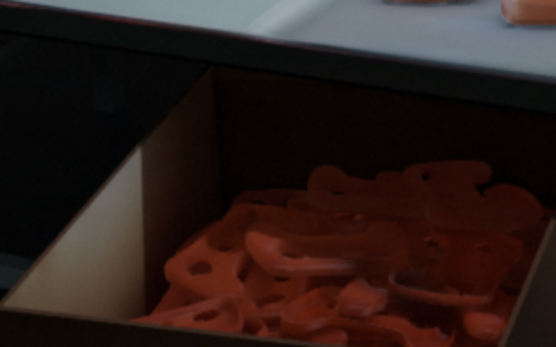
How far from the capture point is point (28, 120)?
11.169 ft

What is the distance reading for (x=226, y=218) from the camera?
1715 millimetres

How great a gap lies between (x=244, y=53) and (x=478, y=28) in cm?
19.5

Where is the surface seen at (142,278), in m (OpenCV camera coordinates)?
(-0.119, 0.093, 1.731)

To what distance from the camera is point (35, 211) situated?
3.071m

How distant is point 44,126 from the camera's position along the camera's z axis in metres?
3.378

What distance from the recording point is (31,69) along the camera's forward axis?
11.883 feet

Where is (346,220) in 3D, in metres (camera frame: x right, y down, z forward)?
(0.062, 0.043, 1.803)

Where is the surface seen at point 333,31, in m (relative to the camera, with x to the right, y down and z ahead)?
(0.046, -0.117, 1.627)

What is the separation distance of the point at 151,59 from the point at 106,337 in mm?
2231

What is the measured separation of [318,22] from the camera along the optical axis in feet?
5.410

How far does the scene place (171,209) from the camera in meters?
1.790

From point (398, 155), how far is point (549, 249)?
38.5cm

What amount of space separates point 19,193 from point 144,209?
1.444 m

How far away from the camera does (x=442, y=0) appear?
1671 millimetres

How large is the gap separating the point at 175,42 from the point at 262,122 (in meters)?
0.232

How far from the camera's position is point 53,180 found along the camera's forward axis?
3172 mm
